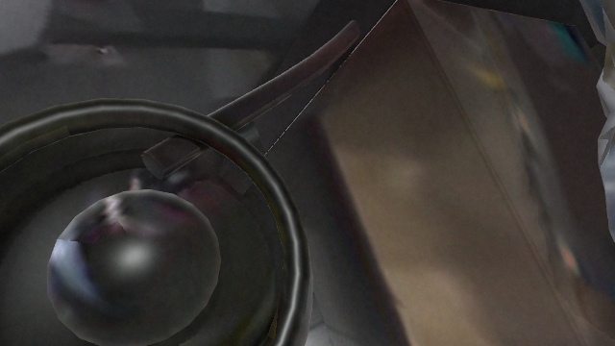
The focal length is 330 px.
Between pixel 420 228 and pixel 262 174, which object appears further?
pixel 420 228

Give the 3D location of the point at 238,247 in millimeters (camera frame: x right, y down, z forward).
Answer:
(-44, 48, 210)

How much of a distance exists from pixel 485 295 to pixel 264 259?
178mm

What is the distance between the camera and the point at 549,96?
0.322 m

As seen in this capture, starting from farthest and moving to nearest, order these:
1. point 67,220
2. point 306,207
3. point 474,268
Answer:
1. point 306,207
2. point 474,268
3. point 67,220

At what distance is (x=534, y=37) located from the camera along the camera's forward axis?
14.28 inches

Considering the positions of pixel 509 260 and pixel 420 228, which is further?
pixel 420 228

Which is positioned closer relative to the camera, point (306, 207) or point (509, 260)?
point (509, 260)

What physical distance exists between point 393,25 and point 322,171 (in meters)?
0.187

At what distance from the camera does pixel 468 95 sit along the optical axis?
25.3cm

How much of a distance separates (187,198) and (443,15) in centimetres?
25.7

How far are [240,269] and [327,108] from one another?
22.4cm

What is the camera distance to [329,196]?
40.5cm

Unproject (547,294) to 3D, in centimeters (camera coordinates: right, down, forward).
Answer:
(16.2, 8.2, 22.1)

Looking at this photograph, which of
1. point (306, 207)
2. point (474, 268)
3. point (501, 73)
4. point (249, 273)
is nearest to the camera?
point (249, 273)

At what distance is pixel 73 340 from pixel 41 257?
4.4 cm

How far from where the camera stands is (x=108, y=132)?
0.212m

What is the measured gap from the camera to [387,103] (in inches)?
11.76

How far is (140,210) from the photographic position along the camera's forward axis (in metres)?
0.148

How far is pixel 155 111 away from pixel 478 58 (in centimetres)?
26.2

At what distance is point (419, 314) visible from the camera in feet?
1.054

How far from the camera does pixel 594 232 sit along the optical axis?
0.266m

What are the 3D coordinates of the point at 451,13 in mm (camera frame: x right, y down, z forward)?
(128, -141, 290)
